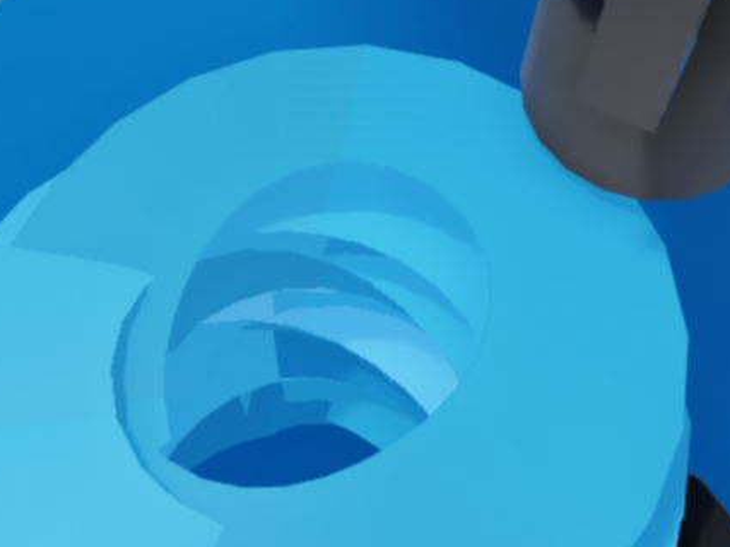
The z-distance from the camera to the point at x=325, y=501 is 0.105 metres.
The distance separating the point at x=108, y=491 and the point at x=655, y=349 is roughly 0.031 metres.
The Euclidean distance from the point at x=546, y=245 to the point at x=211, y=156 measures 0.020 metres.
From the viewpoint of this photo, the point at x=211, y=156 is 0.114 metres away.
